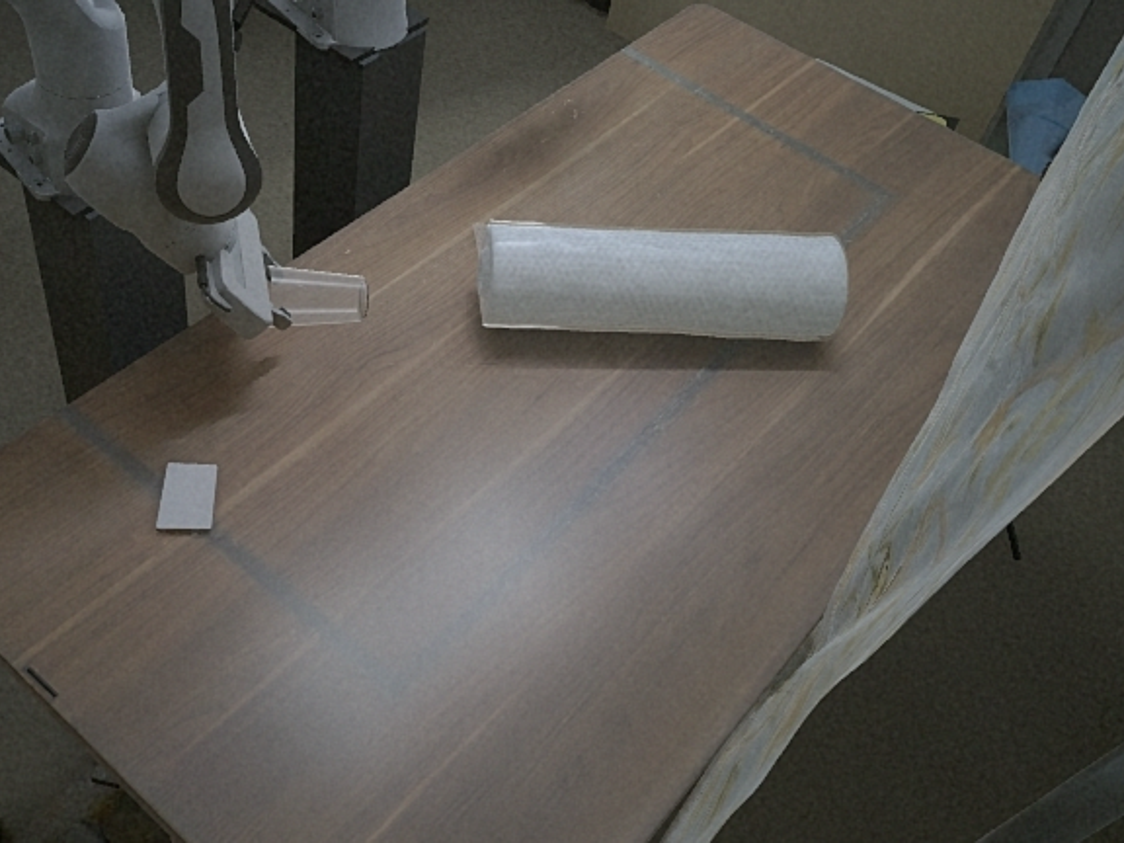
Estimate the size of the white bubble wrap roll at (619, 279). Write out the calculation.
Physical size ≈ 42.7 cm
Edges: (478, 274), (848, 288)
Size in pixels = √((848 − 478)² + (288 − 274)²) = 370 px
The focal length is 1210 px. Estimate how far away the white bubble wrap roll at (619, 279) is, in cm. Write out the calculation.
Distance = focal length × physical size / size in pixels = 1210 × 42.7 / 370 = 139.6 cm
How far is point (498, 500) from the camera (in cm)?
127.3
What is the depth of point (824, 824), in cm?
200.1
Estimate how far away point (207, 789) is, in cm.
104.3
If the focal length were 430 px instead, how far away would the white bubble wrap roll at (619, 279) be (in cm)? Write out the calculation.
Distance = focal length × physical size / size in pixels = 430 × 42.7 / 370 = 49.6 cm
